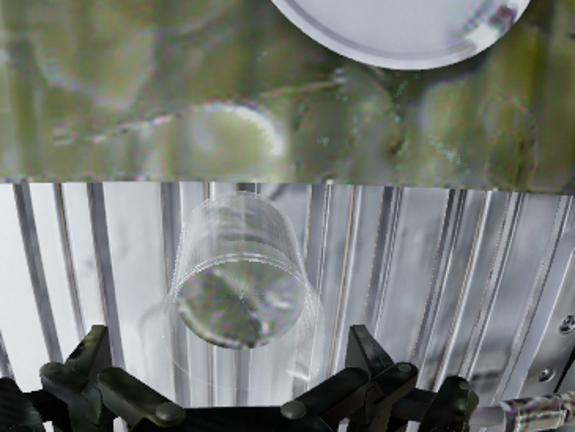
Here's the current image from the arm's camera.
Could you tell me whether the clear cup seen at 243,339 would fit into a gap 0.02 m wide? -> no
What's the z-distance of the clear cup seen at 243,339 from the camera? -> 0.241 m
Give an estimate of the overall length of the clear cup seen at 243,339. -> 0.096 m
